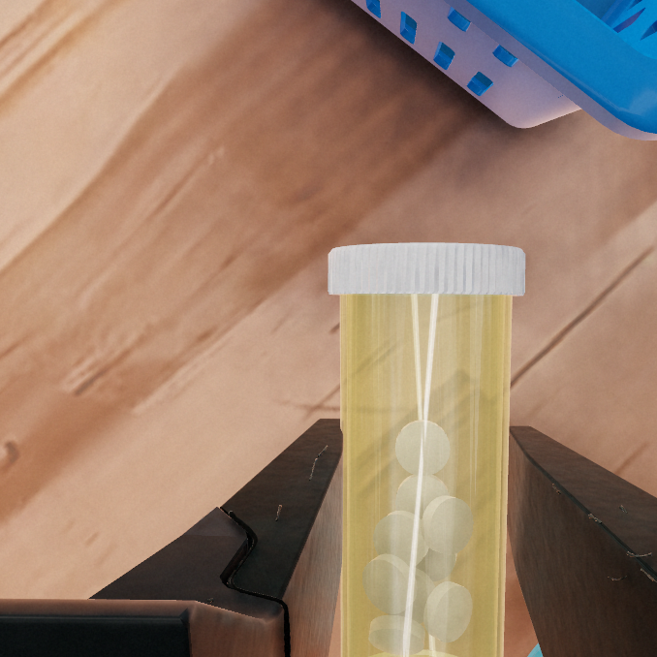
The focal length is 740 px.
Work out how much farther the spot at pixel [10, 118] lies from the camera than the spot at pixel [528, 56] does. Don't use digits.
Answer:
sixty-three millimetres
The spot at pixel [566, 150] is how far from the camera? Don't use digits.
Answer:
one hundred thirty-two millimetres
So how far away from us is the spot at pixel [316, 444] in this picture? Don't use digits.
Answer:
ninety-five millimetres
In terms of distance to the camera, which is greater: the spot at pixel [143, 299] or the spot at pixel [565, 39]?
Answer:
the spot at pixel [143, 299]
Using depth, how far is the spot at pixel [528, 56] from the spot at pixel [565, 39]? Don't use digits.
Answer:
four millimetres
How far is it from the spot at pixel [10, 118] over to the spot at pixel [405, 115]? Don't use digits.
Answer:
seventy-two millimetres
